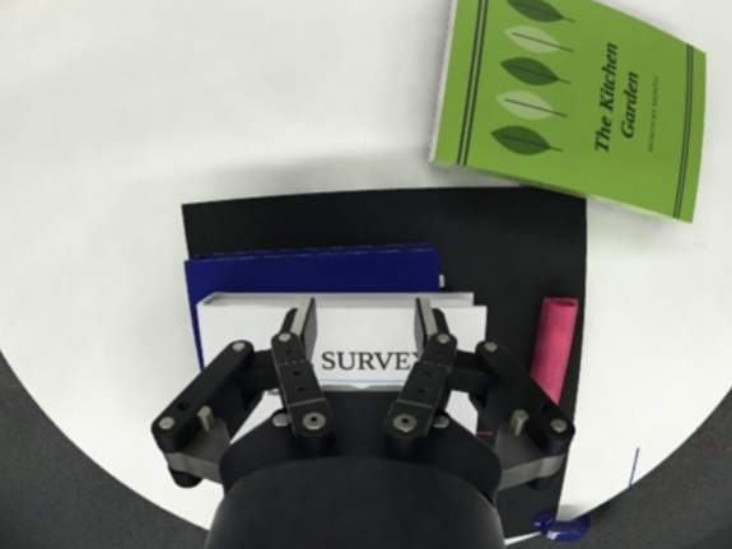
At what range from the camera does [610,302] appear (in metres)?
0.364

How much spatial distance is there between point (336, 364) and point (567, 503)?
0.382 m

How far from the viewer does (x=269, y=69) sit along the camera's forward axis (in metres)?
0.329

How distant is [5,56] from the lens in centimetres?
32.0

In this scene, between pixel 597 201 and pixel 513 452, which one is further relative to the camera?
pixel 597 201

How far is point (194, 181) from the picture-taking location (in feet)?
1.147

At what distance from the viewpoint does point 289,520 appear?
0.065m

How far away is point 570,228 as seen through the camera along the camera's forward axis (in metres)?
0.349

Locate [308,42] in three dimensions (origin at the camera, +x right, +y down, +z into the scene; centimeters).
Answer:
(-5.1, -20.3, 32.4)

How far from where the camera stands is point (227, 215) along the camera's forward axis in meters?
0.353

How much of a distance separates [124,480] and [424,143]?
52.2cm

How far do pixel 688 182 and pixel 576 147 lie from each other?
0.419 ft

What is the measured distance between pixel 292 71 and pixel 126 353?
1.065 feet

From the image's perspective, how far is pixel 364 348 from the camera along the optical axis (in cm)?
25.0

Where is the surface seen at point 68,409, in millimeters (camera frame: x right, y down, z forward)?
(-368, 165, 403)

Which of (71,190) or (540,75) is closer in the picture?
(540,75)

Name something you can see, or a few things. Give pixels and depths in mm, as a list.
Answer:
- green book (518, 75): 283 mm
- blue curved handle (573, 529): 399 mm
- blue book (247, 278): 282 mm

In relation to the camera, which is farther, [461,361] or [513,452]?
[461,361]
